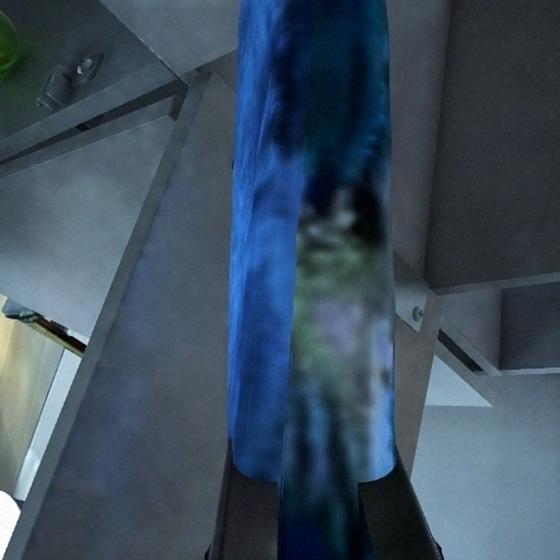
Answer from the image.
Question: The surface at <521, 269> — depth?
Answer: Roughly 0.303 m.

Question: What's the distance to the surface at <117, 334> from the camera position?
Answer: The depth is 0.178 m.

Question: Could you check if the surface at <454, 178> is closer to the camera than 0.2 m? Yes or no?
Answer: no

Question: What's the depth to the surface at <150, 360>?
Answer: It's roughly 0.186 m from the lens.

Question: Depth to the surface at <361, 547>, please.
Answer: Close to 0.068 m.

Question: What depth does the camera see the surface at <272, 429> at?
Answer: It's about 0.072 m away.

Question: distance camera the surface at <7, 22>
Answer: The depth is 0.312 m.

